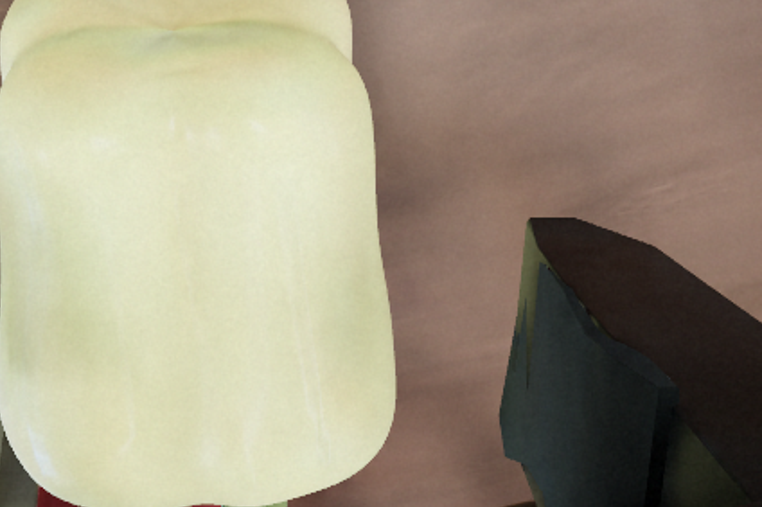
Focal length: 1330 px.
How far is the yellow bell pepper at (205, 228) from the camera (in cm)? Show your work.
True span ~ 3.7 cm
Edge pixels: (0, 232), (377, 226)
Span in pixels = sqrt((377 - 0)**2 + (232 - 226)**2) = 377 px
Distance from the camera = focal length * true span / span in pixels = 1330 * 3.7 / 377 = 13.1 cm
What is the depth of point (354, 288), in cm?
13.4
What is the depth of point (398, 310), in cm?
18.6
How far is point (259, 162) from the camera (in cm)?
12.1
